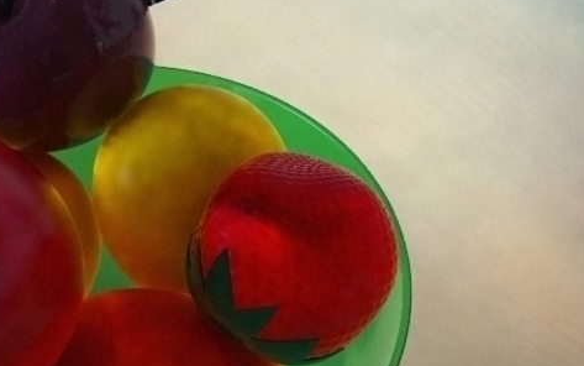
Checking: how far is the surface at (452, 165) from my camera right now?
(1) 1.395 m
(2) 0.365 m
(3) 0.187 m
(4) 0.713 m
(2) 0.365 m
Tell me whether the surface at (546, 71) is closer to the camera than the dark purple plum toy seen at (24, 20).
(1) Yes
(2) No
(2) No
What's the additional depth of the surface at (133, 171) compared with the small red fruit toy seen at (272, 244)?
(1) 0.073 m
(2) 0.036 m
(2) 0.036 m
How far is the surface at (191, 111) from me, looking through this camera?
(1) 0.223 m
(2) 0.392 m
(1) 0.223 m
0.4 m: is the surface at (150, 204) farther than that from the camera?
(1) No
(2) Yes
(1) No
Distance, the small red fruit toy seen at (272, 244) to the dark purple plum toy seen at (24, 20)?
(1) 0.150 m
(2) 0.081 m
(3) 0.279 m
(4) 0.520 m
(2) 0.081 m
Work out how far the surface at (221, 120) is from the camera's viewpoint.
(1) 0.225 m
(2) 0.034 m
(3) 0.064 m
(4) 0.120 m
(1) 0.225 m
